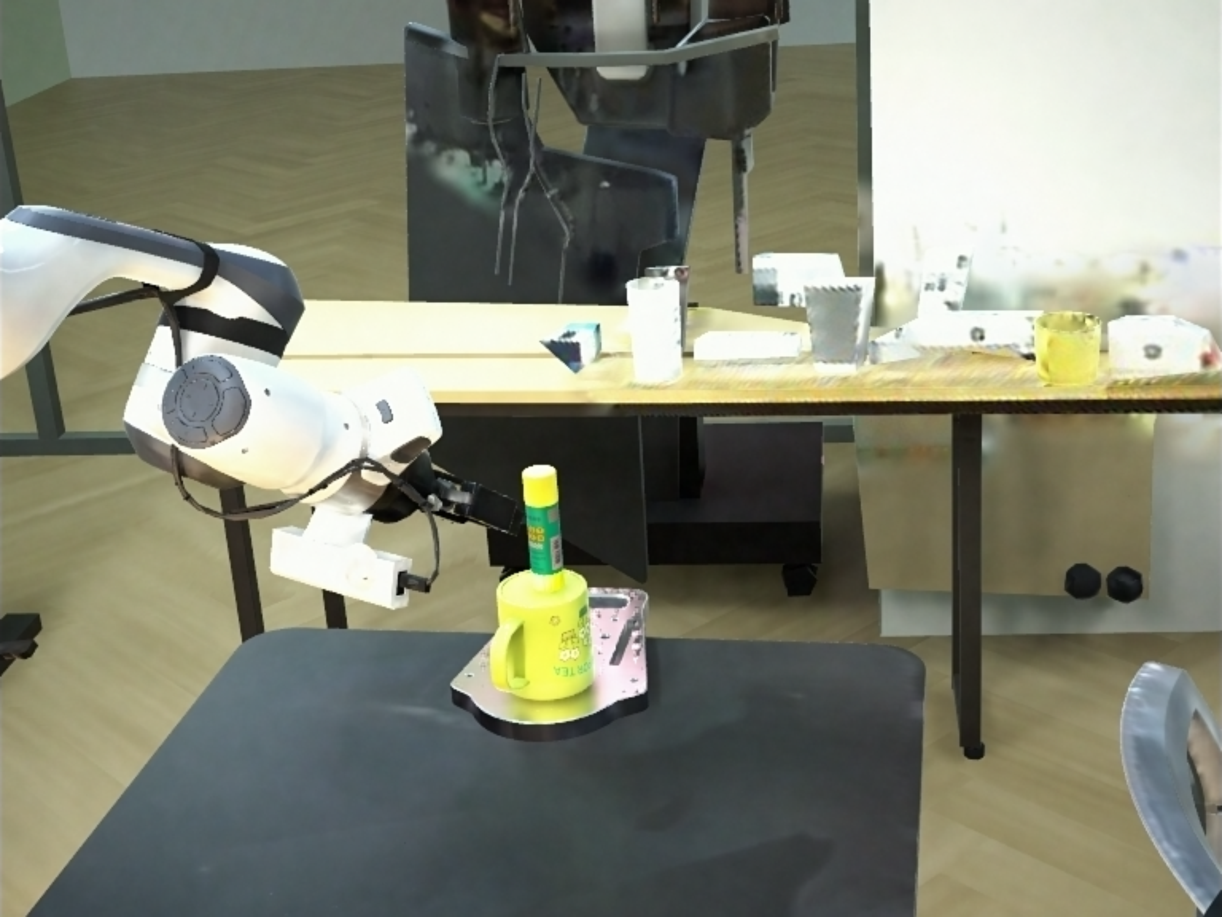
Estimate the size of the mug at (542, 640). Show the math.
Real size ~ 10.0 cm
Opposite edges: (542, 592), (542, 700)
Size in the image = 700 - 592 = 108 px
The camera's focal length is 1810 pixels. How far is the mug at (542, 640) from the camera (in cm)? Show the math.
Depth = focal length * real size / size in the image = 1810 * 10.0 / 108 = 167.6 cm
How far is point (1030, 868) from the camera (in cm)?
264.7
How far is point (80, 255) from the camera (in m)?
1.236
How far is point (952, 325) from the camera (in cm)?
264.6
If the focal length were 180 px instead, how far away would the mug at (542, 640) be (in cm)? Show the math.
Depth = focal length * real size / size in the image = 180 * 10.0 / 108 = 16.7 cm
